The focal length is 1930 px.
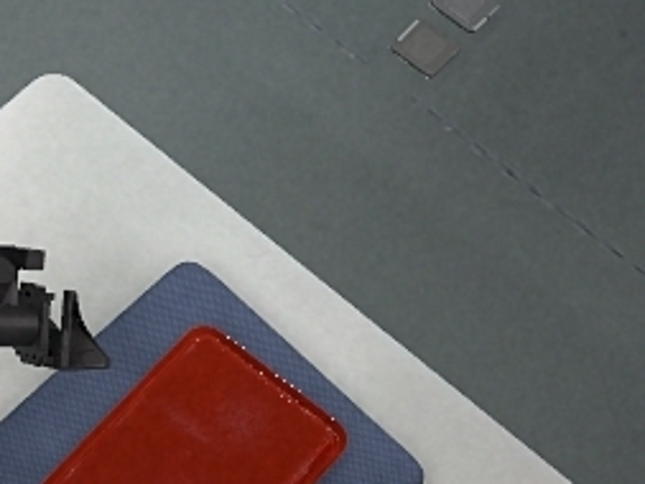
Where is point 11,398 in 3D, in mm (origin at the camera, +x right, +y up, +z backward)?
(-415, -209, -2557)

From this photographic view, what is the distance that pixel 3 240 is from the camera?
8.768 feet

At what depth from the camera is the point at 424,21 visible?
12.543ft

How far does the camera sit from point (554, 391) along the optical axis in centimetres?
346.9

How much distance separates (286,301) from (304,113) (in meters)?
1.09

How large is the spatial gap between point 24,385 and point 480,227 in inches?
50.23

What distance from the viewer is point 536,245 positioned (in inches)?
142.19

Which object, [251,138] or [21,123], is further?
[251,138]

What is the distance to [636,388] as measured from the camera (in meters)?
3.49

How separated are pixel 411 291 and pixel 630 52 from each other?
70.1 cm

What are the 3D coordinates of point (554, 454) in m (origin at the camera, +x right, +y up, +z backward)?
(0.401, -0.371, -3.409)

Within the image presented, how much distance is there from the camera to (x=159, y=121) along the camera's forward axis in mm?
3668

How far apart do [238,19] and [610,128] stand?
0.74 m

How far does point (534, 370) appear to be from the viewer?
137.21 inches

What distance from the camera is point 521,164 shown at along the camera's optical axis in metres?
3.70

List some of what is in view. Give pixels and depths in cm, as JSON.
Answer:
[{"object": "blue mat", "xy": [62, 411], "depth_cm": 251.7}, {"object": "red tray", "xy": [212, 480], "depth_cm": 245.9}]
